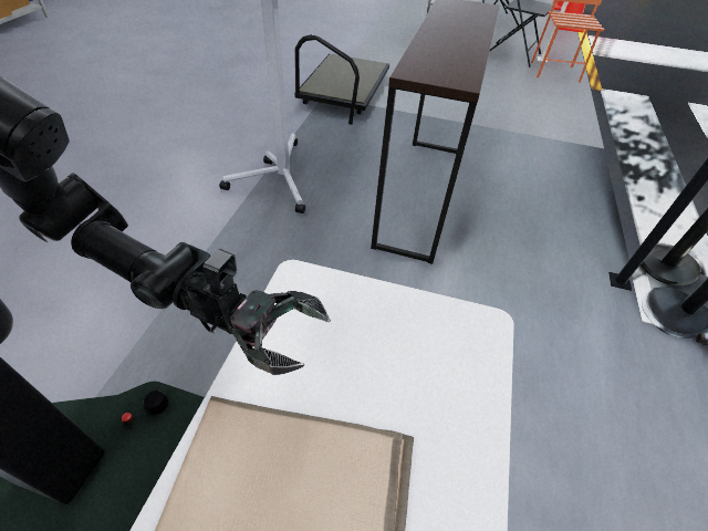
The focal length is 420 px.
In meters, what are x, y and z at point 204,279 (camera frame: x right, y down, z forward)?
(-0.262, 0.024, 0.736)

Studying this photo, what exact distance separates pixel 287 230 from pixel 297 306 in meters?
1.616

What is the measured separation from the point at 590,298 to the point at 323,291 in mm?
1655

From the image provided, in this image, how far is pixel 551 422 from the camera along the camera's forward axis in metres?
1.657

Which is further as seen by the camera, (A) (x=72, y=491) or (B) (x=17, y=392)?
(A) (x=72, y=491)

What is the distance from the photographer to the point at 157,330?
6.075 feet

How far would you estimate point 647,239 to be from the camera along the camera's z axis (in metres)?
1.965

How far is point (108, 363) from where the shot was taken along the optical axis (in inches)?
68.22

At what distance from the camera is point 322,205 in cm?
249.0

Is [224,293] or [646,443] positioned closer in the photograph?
[224,293]

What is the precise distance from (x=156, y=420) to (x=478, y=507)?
972 millimetres

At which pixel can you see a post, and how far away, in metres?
(658, 315), 2.011 metres

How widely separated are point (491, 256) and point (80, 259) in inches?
83.51

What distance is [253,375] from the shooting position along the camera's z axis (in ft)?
2.859

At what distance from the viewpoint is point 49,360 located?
1729 millimetres

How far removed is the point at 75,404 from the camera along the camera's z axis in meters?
1.287

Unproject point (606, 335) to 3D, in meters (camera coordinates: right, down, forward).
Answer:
(1.173, 0.326, 1.952)

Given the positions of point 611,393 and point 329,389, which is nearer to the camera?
point 329,389
